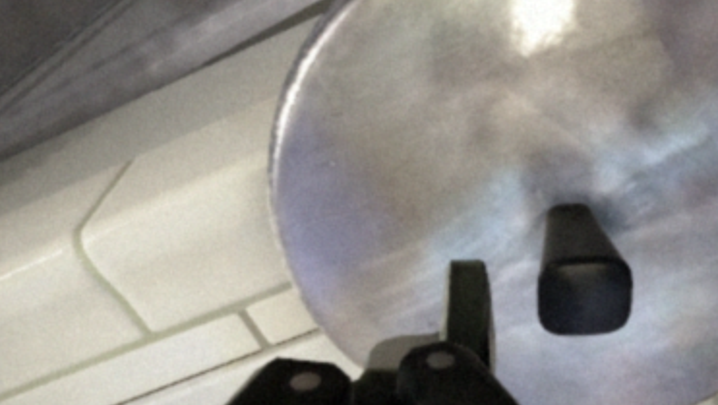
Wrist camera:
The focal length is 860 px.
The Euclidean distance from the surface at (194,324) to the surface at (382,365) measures 15.6 cm.
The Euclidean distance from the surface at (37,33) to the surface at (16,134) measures 34.6 cm.
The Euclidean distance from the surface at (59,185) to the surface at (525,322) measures 23.3 cm.
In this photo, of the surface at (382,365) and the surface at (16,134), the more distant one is the surface at (16,134).
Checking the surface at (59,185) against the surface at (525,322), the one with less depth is the surface at (525,322).
